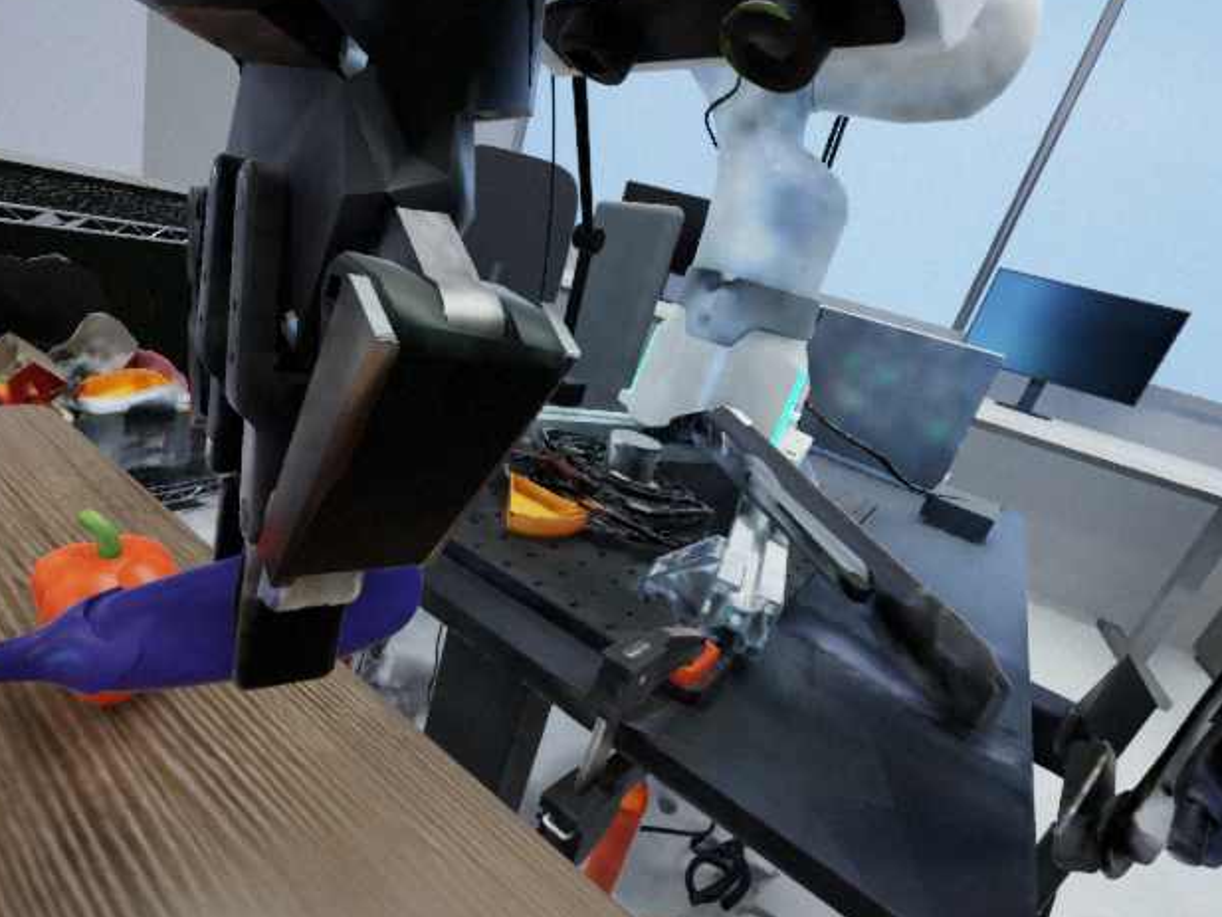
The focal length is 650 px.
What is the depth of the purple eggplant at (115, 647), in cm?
13.8
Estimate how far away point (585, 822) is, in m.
0.301
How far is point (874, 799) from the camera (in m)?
0.309
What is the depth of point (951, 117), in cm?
48.0
